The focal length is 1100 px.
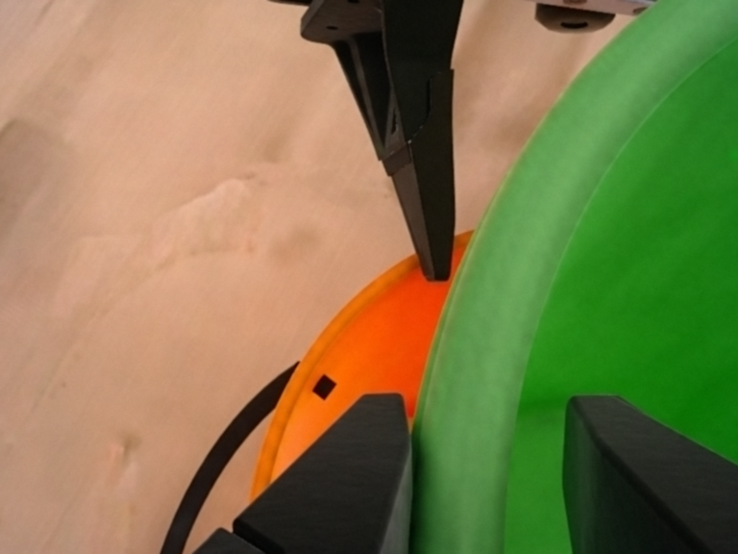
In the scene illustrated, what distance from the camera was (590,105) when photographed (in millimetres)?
104

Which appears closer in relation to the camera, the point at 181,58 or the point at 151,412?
the point at 151,412

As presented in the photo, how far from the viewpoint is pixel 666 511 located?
0.07 metres

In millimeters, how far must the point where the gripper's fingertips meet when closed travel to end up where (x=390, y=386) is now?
275

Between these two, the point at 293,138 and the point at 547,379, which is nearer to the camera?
the point at 547,379

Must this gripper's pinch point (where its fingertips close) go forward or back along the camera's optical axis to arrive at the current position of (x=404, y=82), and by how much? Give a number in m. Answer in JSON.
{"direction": "forward", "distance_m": 0.152}

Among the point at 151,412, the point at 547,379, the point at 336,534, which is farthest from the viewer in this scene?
the point at 151,412

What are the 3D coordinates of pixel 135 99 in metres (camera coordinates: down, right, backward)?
(-0.069, -0.091, -0.427)

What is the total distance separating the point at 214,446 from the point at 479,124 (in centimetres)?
20.4

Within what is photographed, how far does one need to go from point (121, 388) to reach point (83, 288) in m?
0.04

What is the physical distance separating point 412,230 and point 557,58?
23.4cm

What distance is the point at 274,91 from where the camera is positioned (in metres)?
0.44

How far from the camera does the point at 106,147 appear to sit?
0.42 metres

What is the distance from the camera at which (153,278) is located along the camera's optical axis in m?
0.41

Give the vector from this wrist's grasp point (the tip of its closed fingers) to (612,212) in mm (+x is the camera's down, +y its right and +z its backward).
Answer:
(-24, 23, -42)

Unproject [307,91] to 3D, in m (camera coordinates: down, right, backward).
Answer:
(-0.075, -0.025, -0.447)

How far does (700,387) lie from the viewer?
237mm

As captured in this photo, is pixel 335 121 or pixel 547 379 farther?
pixel 335 121

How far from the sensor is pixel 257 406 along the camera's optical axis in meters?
0.31

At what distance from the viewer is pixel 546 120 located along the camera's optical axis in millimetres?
106

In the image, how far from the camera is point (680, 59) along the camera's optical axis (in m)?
0.11

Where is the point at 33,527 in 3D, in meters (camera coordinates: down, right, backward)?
(0.083, -0.112, -0.368)

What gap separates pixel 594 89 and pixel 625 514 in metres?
0.04

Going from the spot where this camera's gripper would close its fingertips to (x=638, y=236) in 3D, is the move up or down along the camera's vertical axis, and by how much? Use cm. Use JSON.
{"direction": "up", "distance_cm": 2.2}

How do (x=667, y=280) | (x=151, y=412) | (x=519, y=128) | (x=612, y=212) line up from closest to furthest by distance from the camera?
(x=612, y=212) < (x=667, y=280) < (x=151, y=412) < (x=519, y=128)

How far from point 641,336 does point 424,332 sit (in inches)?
4.95
